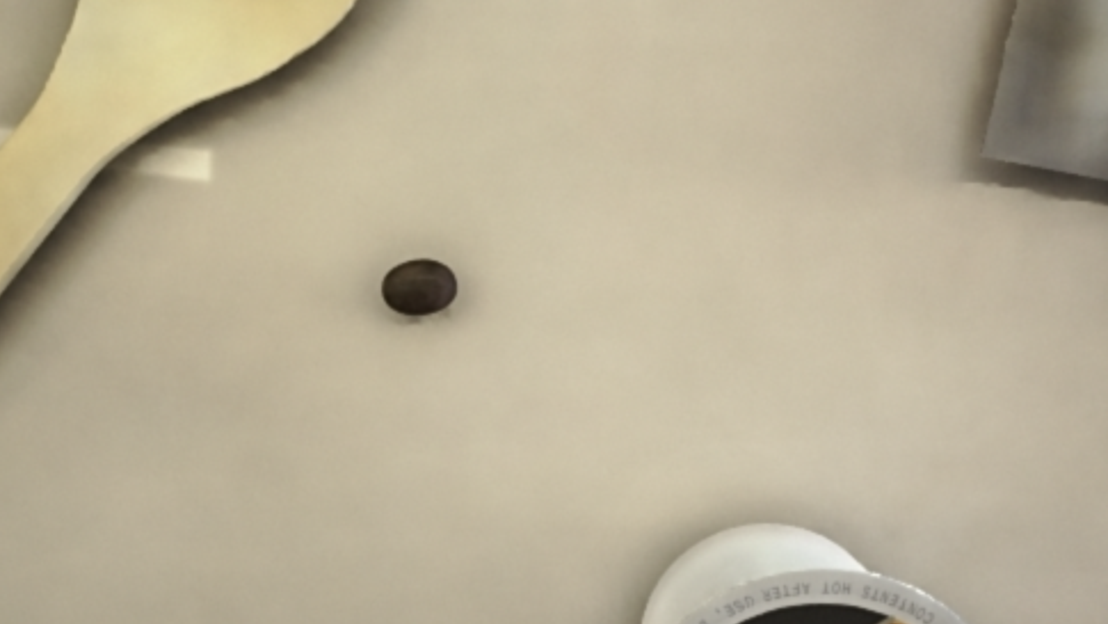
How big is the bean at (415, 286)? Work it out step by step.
True size ≈ 1.1 cm
Edges: (382, 286), (456, 286)
Size in the image = 456 - 382 = 74 px
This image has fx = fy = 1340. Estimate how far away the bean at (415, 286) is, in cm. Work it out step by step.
Distance from the camera = focal length · true size / size in the image = 1340 · 1.1 / 74 = 19.9 cm
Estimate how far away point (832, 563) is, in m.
0.184
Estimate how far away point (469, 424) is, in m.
0.206
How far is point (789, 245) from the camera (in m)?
0.200
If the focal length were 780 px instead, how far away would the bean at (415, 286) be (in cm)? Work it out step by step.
Distance from the camera = focal length · true size / size in the image = 780 · 1.1 / 74 = 11.6 cm
